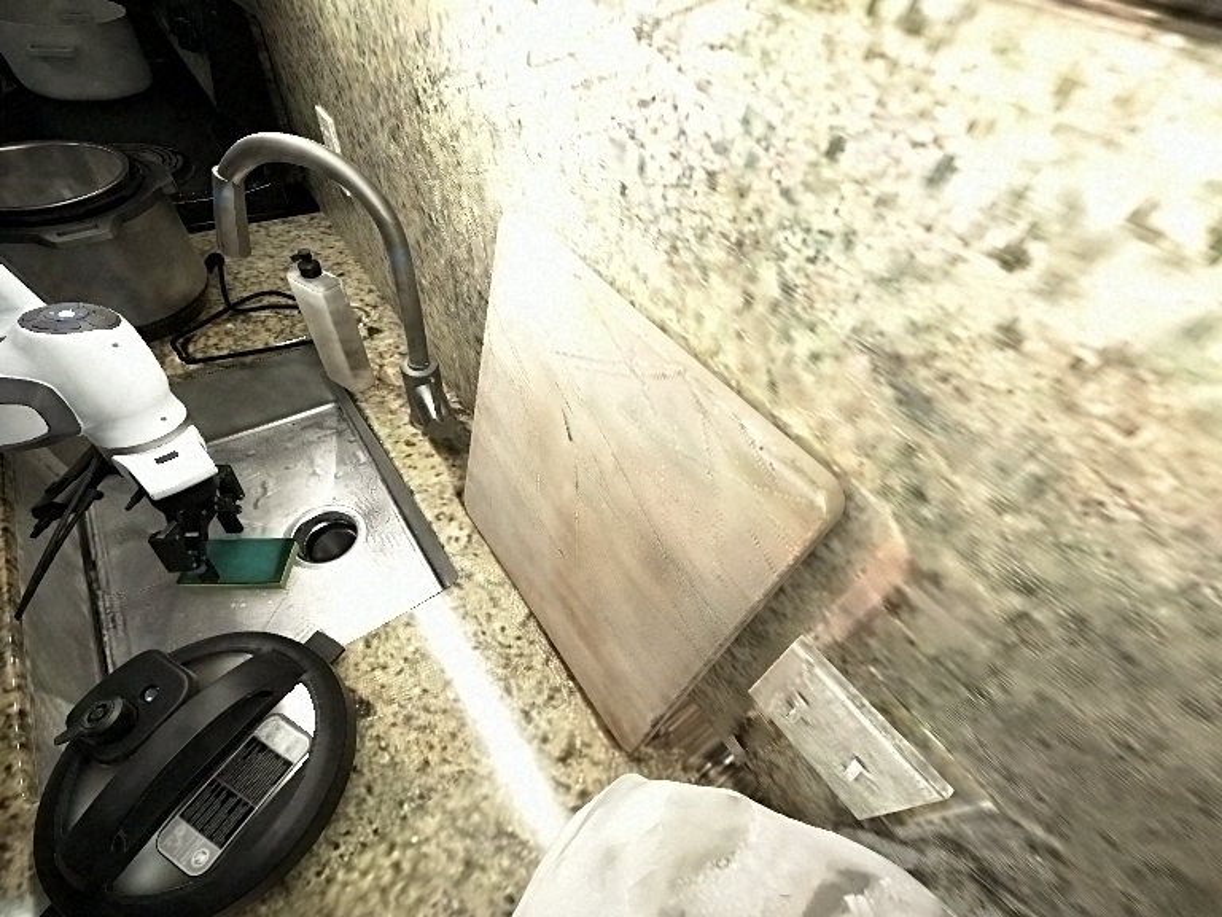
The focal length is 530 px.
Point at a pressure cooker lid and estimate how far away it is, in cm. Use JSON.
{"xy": [233, 715], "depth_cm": 44.9}
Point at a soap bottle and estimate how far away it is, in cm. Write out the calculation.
Location: (339, 365)
Opposite edges: (313, 278), (361, 393)
Span in the image = sqrt((361 - 313)**2 + (393 - 278)**2) = 125 px
True span ~ 17.8 cm
Depth = focal length * true span / span in the image = 530 * 17.8 / 125 = 75.5 cm
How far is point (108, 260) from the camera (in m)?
0.689
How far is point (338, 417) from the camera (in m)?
0.947
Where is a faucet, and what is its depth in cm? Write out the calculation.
Location: (436, 405)
Opposite edges: (417, 366), (441, 437)
Span in the image = sqrt((441 - 417)**2 + (437 - 366)**2) = 75 px
True span ~ 9.7 cm
Depth = focal length * true span / span in the image = 530 * 9.7 / 75 = 68.5 cm
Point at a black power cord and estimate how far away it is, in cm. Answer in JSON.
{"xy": [218, 261], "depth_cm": 89.6}
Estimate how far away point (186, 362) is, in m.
0.763
